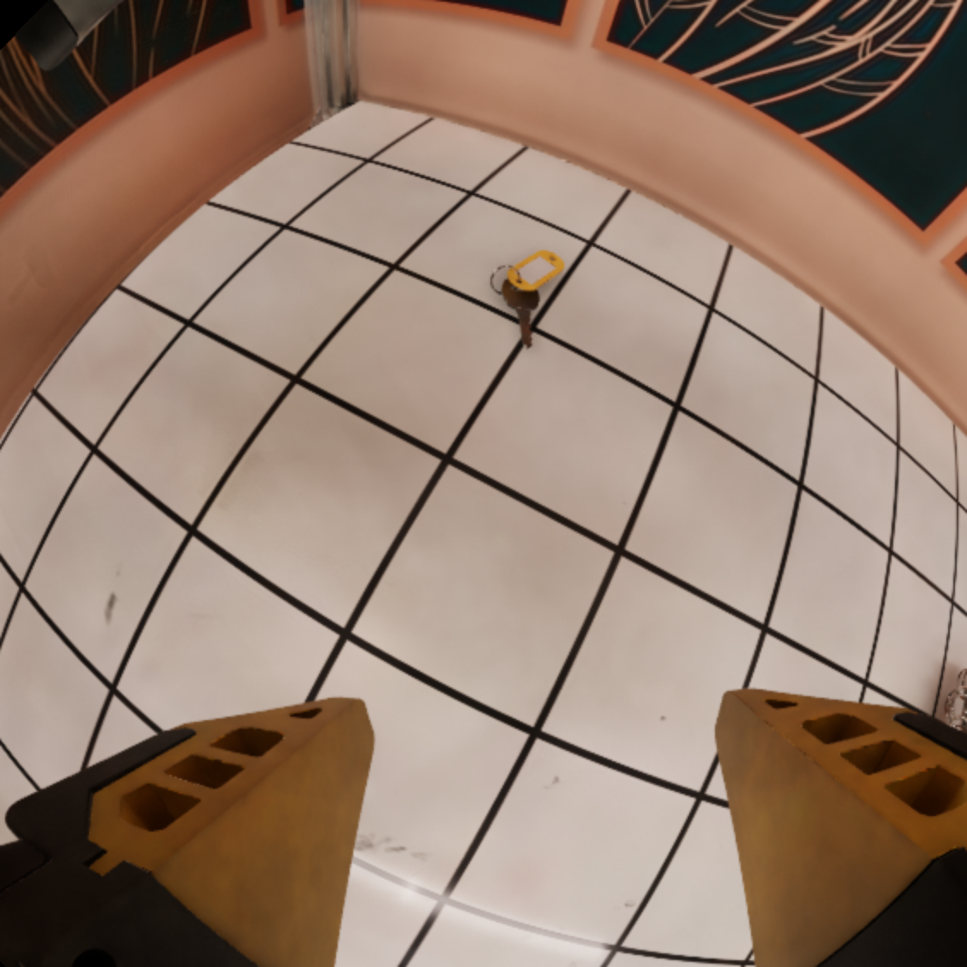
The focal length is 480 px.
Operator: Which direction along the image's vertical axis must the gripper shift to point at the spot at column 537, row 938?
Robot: down
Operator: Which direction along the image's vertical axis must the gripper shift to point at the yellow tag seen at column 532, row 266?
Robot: up
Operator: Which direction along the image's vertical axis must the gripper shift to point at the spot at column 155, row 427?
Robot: up
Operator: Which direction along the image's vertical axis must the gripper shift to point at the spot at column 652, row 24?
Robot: up
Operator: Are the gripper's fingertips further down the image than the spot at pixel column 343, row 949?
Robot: no
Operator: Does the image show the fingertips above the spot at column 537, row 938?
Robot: yes
